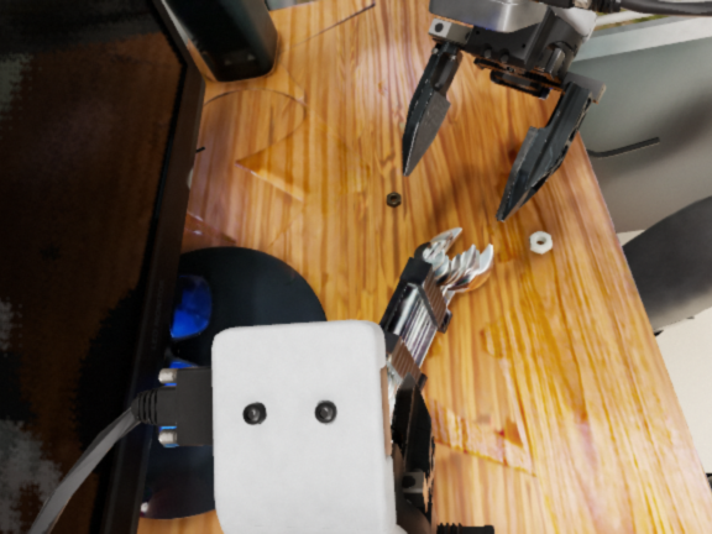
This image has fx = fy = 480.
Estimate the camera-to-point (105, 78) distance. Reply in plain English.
The camera is 294 mm from point (105, 78).

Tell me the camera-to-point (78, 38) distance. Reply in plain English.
Close to 274 mm.

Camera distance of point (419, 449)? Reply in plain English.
Close to 191 mm.

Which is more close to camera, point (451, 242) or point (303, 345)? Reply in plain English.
Looks like point (303, 345).

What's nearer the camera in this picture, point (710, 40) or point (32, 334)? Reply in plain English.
Point (32, 334) is nearer the lens.

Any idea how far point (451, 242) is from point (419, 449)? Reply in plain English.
Straight line: 205 mm.

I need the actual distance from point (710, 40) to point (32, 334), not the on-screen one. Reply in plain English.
It comes to 926 mm.

